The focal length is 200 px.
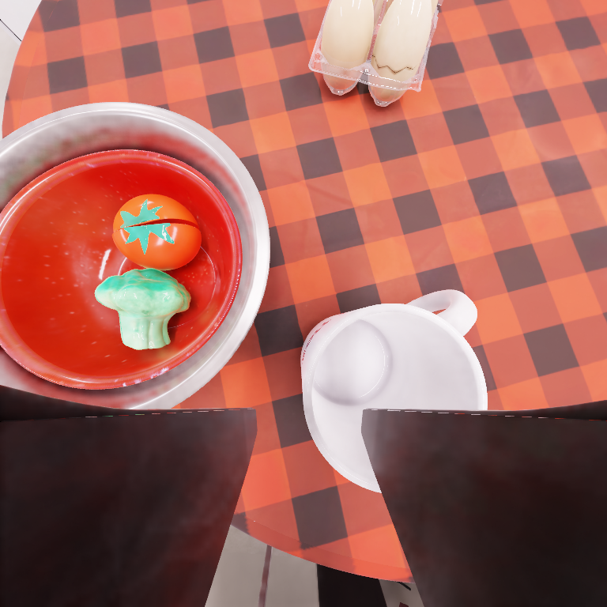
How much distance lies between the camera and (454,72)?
0.219 meters

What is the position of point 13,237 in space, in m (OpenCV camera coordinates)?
(-0.196, -0.045, 0.134)

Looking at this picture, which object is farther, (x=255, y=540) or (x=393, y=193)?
(x=255, y=540)

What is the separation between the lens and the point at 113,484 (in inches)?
0.87

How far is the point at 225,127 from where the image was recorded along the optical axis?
209 mm

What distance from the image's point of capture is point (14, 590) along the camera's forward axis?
0.015 meters

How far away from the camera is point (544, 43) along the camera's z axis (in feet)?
0.734

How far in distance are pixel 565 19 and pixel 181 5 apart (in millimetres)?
440

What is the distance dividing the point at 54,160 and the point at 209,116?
0.144 metres

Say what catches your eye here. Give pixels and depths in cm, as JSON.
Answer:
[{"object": "red tomato", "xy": [158, 249], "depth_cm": 14.8}, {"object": "green broccoli", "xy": [138, 303], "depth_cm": 13.2}, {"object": "egg", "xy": [406, 47], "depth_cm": 16.2}]

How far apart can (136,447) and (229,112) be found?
295 mm

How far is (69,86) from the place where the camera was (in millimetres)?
214

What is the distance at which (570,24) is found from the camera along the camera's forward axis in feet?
0.745

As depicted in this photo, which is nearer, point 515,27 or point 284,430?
point 284,430

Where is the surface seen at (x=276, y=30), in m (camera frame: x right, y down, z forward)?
(-0.031, -0.307, 0.223)

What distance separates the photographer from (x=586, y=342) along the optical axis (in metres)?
0.186

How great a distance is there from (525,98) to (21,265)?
48.7 centimetres

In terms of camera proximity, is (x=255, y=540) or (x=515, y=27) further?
(x=255, y=540)
